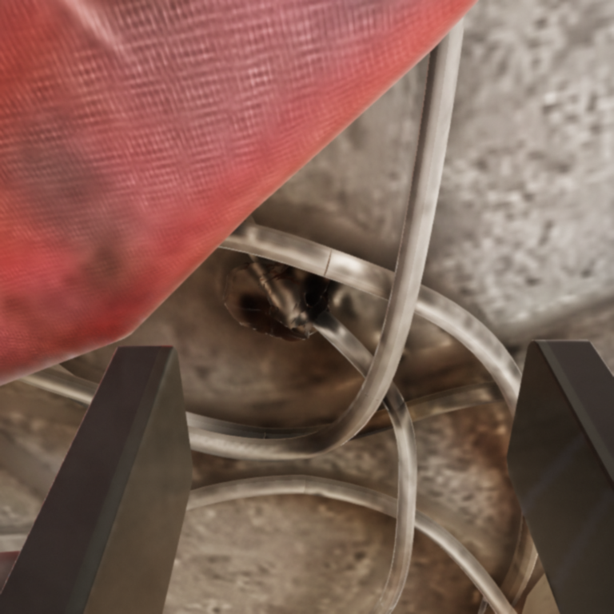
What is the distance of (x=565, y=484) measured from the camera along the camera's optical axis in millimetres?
67

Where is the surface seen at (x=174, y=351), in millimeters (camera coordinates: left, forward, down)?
(16, 76, 5)

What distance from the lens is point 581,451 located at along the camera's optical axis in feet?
0.207

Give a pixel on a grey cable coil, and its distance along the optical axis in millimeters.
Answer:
(392, 505), 219 millimeters

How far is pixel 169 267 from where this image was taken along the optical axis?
0.105m

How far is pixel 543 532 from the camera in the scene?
0.242 feet

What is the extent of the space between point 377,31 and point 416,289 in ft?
0.273

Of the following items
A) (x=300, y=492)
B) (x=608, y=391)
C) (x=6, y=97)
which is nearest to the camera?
(x=608, y=391)

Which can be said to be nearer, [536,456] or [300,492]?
[536,456]

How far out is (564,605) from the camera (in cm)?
6.8

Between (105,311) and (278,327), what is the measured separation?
76 mm

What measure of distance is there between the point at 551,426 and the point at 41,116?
0.258 feet

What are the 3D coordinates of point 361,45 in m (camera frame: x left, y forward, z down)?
(-0.007, 0.083, -0.033)

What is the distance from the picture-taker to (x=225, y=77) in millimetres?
86

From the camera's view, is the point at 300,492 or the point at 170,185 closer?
the point at 170,185

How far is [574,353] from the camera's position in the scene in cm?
7.4

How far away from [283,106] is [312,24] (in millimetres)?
11

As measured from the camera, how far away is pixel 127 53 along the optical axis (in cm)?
8.6
